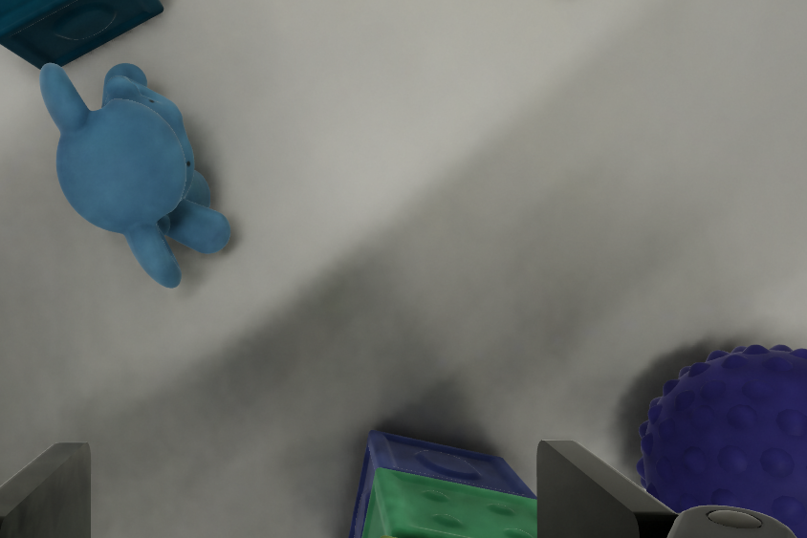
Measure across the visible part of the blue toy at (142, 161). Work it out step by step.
Physical size ≈ 4.3 cm
Edge pixels: (64, 195), (189, 141)
Size in pixels = √((189 − 64)² + (195 − 141)²) = 136 px
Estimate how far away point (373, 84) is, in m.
0.299
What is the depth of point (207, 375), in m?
0.299
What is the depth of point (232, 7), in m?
0.301
